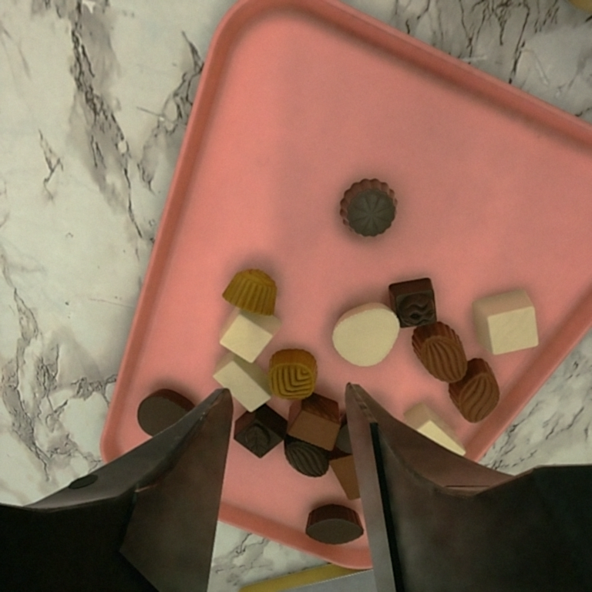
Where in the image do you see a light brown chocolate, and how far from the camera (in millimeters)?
[251,285], 192 millimeters

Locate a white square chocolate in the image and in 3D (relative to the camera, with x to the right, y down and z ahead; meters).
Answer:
(513, 328), at (0.110, 0.017, 0.194)

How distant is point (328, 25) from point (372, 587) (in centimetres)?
38.4

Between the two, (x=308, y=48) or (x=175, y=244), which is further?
(x=175, y=244)

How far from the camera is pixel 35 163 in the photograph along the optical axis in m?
0.203

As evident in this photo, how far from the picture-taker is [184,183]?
0.190 metres

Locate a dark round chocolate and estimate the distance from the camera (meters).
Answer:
(361, 208), 0.176 meters

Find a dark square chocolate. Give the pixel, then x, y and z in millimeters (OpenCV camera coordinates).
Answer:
[412,304], at (58, 4, 191)

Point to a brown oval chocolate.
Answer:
(479, 401)

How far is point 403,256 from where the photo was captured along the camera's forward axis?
0.660ft

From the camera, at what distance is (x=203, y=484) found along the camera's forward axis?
0.349 feet

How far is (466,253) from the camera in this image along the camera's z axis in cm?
19.8

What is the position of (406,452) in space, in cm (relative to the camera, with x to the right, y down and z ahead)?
(2.4, 3.4, 8.2)

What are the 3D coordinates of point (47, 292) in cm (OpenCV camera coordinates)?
(-15.1, -0.2, 23.2)

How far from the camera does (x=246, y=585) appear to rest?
32.1 cm

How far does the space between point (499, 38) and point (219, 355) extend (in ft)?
0.693

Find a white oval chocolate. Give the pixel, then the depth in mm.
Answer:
(357, 342), 206 mm

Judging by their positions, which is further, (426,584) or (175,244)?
(175,244)

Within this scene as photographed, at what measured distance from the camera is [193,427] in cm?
10.4

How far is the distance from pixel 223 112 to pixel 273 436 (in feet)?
0.599

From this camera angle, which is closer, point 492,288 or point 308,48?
point 308,48

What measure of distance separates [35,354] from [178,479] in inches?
8.58

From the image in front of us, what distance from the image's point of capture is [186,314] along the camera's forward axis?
22.6cm
